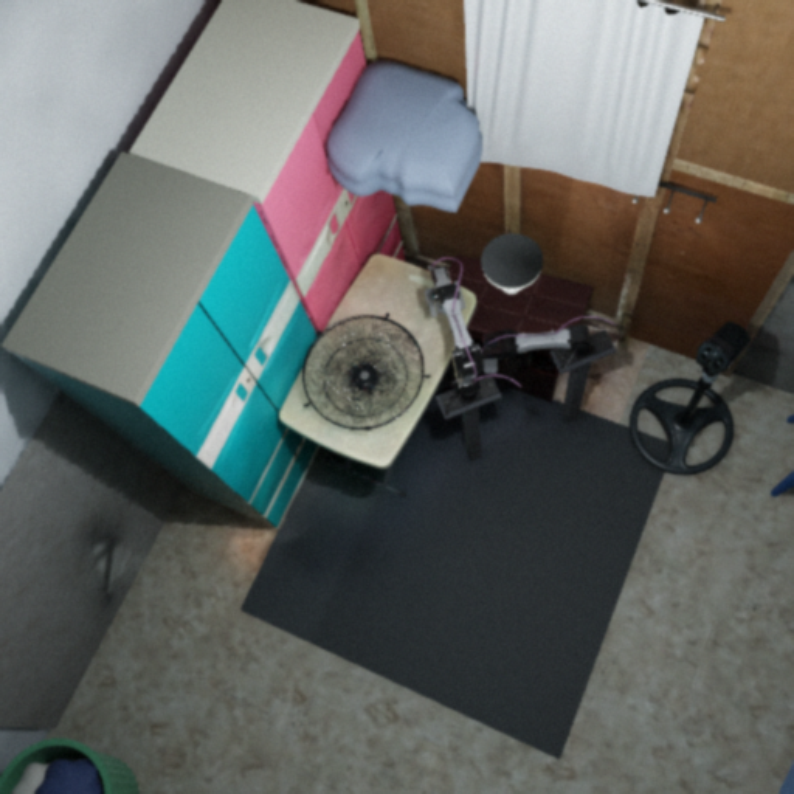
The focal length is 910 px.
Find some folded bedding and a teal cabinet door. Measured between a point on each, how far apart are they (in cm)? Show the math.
Folded bedding: at (425, 129), depth ≈ 283.9 cm
Teal cabinet door: at (248, 270), depth ≈ 281.3 cm
Gap across the image ≈ 70.8 cm
Depth gap = 283.9 − 281.3 = 2.6 cm
Total distance = √(gap across the image² + depth gap²) = √(70.8² + 2.6²) = 70.8 cm
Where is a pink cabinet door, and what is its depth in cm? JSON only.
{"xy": [292, 205], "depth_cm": 289.0}
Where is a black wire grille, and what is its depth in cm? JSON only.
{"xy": [371, 379], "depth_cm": 338.3}
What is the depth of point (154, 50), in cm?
283.7
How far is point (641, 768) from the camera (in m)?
3.496
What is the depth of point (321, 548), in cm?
395.2
